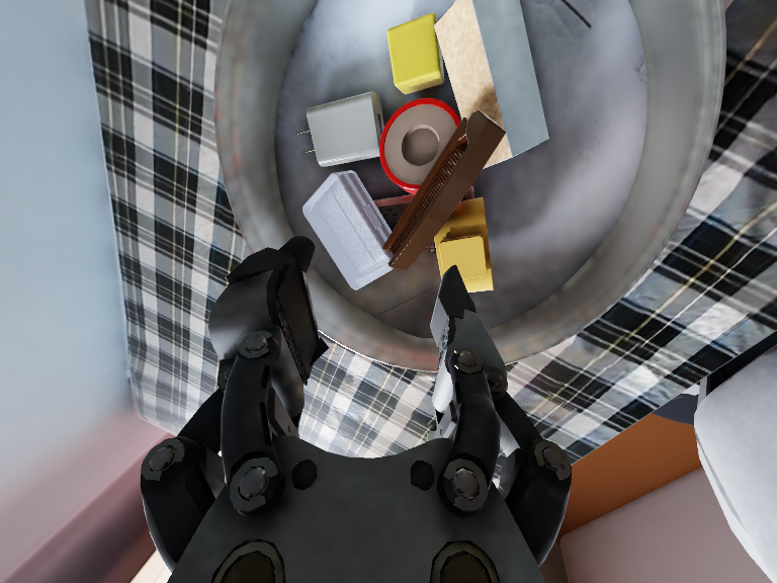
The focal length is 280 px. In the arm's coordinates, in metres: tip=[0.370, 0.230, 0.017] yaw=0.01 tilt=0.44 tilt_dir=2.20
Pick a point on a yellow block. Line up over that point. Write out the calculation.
Yellow block: pixel (411, 71)
Where the gripper would land: (400, 247)
Gap right in the image ≈ -0.005 m, after correcting for the viewing angle (in raw pixels, the point is right of the landing spot)
Gap up in the image ≈ 0.094 m
Image right, in the arm's axes = (cos(yaw), sin(yaw)) = (cos(0.01), sin(0.01)) = (1.000, 0.010)
Image up, in the arm's axes = (-sin(yaw), cos(yaw)) = (-0.010, 1.000)
Move = gap right × image right + gap up × image up = -0.005 × (1.000, 0.010) + 0.094 × (-0.010, 1.000) = (-0.006, 0.094) m
New position = tip + move = (0.370, 0.230) + (-0.006, 0.094) = (0.364, 0.324) m
Distance to move = √((-0.006)² + 0.094²) = 0.094 m
Lined up before the move (within 0.02 m)? 0.094 ≥ 0.02, so no
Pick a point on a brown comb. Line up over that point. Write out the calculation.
Brown comb: pixel (458, 174)
Where the gripper would land: (400, 247)
Gap right in the image ≈ 0.029 m
Gap up in the image ≈ 0.043 m
Image right, in the arm's axes = (cos(yaw), sin(yaw)) = (cos(0.01), sin(0.01)) = (1.000, 0.010)
Image up, in the arm's axes = (-sin(yaw), cos(yaw)) = (-0.010, 1.000)
Move = gap right × image right + gap up × image up = 0.029 × (1.000, 0.010) + 0.043 × (-0.010, 1.000) = (0.029, 0.043) m
New position = tip + move = (0.370, 0.230) + (0.029, 0.043) = (0.399, 0.273) m
Distance to move = √(0.029² + 0.043²) = 0.052 m
Lined up before the move (within 0.02 m)? 0.052 ≥ 0.02, so no
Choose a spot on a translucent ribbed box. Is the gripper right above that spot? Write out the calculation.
Translucent ribbed box: pixel (337, 207)
Where the gripper would land: (400, 247)
Gap right in the image ≈ -0.054 m
Gap up in the image ≈ 0.016 m
Image right, in the arm's axes = (cos(yaw), sin(yaw)) = (cos(0.01), sin(0.01)) = (1.000, 0.010)
Image up, in the arm's axes = (-sin(yaw), cos(yaw)) = (-0.010, 1.000)
Move = gap right × image right + gap up × image up = -0.054 × (1.000, 0.010) + 0.016 × (-0.010, 1.000) = (-0.054, 0.015) m
New position = tip + move = (0.370, 0.230) + (-0.054, 0.015) = (0.316, 0.245) m
Distance to move = √((-0.054)² + 0.015²) = 0.056 m
Lined up (within 0.02 m)? 0.056 ≥ 0.02, so no
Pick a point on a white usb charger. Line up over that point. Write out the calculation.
White usb charger: pixel (338, 132)
Where the gripper would land: (400, 247)
Gap right in the image ≈ -0.054 m
Gap up in the image ≈ 0.064 m
Image right, in the arm's axes = (cos(yaw), sin(yaw)) = (cos(0.01), sin(0.01)) = (1.000, 0.010)
Image up, in the arm's axes = (-sin(yaw), cos(yaw)) = (-0.010, 1.000)
Move = gap right × image right + gap up × image up = -0.054 × (1.000, 0.010) + 0.064 × (-0.010, 1.000) = (-0.055, 0.063) m
New position = tip + move = (0.370, 0.230) + (-0.055, 0.063) = (0.315, 0.293) m
Distance to move = √((-0.055)² + 0.063²) = 0.084 m
Lined up before the move (within 0.02 m)? 0.084 ≥ 0.02, so no
